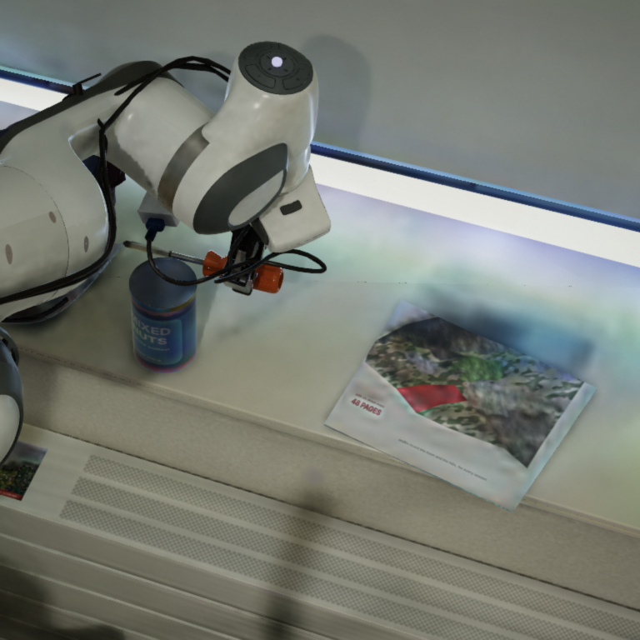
Query: What depth does the camera see the blue can located at [167, 309] at?
Result: 1.57 m.
Query: Does the printed picture sheet located at [465, 424] lie beyond 1 m of the camera? Yes or no?
Result: Yes.
Query: what's the real distance the point at [475, 316] to the point at [237, 507]
Result: 0.36 m.
Query: Looking at this photo, what's the depth of the point at [327, 314]?
Result: 1.73 m.
